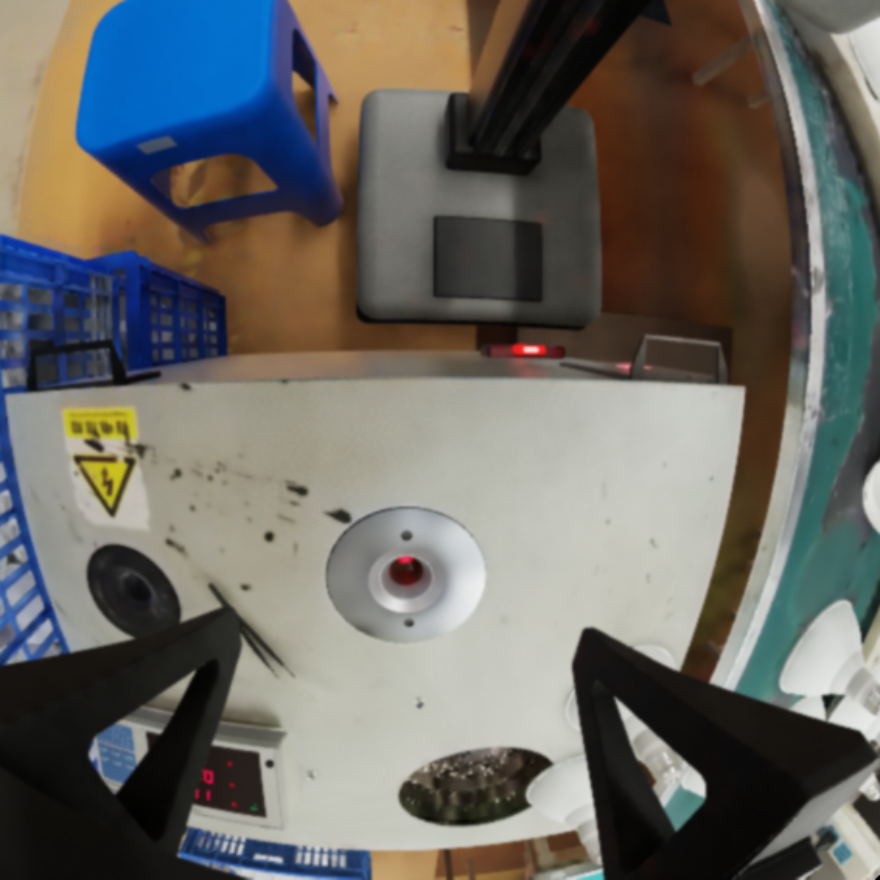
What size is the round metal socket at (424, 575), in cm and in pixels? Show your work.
Actual size ≈ 11.9 cm
Edges: (326, 575), (486, 575)
Size in pixels = 486 - 326 = 160 px
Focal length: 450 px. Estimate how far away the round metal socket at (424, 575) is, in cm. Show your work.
Distance from the camera = focal length · actual size / size in pixels = 450 · 11.9 / 160 = 33.5 cm
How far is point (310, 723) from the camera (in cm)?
35.3
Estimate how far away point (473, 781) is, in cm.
46.6
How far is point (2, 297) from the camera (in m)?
0.34
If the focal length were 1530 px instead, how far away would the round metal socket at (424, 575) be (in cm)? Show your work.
Distance from the camera = focal length · actual size / size in pixels = 1530 · 11.9 / 160 = 113.8 cm
